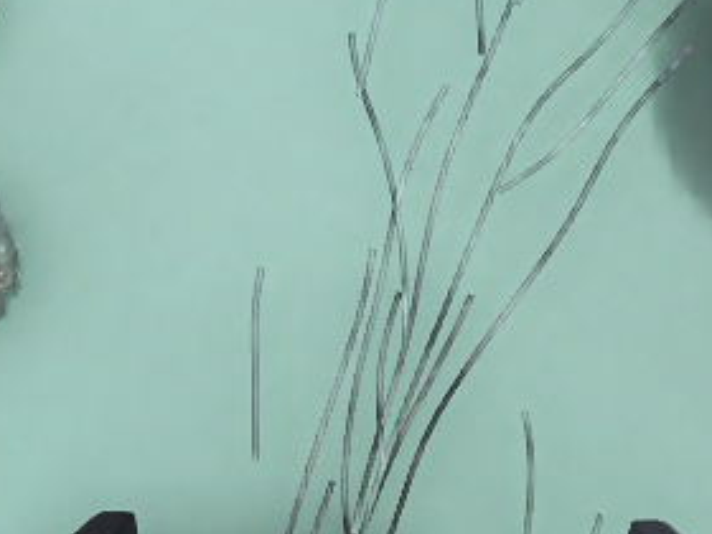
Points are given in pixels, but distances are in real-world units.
| Euclidean point (588, 263)–point (194, 161) | 2.4 inches. |
| camera range to point (263, 469) | 8.2 inches. |
| depth of point (217, 497) | 8.2 inches. |
| point (682, 441) observed depth | 8.1 inches. |
| point (588, 263) z-depth | 8.2 inches. |
